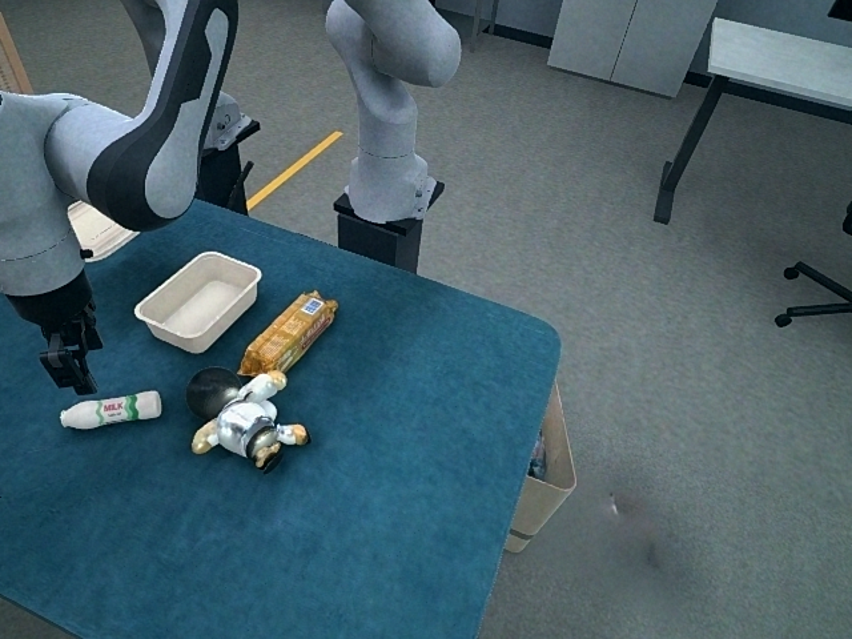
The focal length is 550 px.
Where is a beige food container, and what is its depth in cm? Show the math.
Position in the image: (191, 314)
Opposite edges: (159, 339), (238, 261)
Apparent size = √((238 - 159)² + (339 - 261)²) = 111 px
Real size ≈ 17.9 cm
Depth = focal length · real size / apparent size = 550 · 17.9 / 111 = 88.7 cm
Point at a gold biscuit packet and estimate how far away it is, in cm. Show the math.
Position in the image: (273, 345)
Opposite edges: (250, 376), (326, 300)
Apparent size = √((326 - 250)² + (376 - 300)²) = 107 px
Real size ≈ 17.0 cm
Depth = focal length · real size / apparent size = 550 · 17.0 / 107 = 87.4 cm
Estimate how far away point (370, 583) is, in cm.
64.8
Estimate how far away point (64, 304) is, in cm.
57.5
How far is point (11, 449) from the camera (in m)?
0.718
